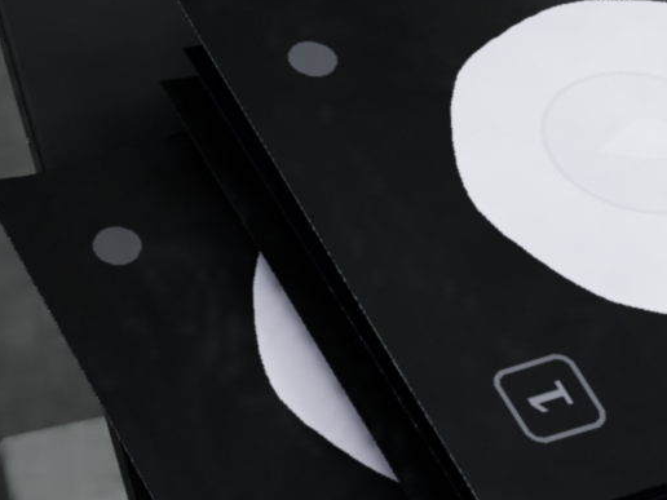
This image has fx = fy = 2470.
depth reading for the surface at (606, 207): 17 inches
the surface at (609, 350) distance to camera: 16 inches
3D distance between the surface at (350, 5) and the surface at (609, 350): 4 inches
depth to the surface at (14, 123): 67 inches
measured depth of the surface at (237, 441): 16 inches
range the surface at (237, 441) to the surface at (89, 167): 3 inches
